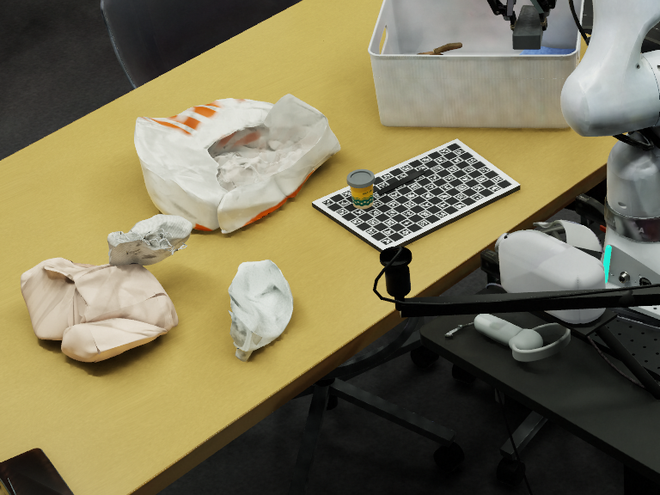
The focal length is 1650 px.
What's the range from the camera to the controller @ column 520, row 341? Answer: 2.56 m
Which has the lower depth value, the headset @ column 571, row 266 or the yellow container @ column 363, row 182? Answer: the headset
Find the real distance, not the image one, between the headset @ column 571, row 266 and the controller @ column 520, row 341. Answer: 0.20 m
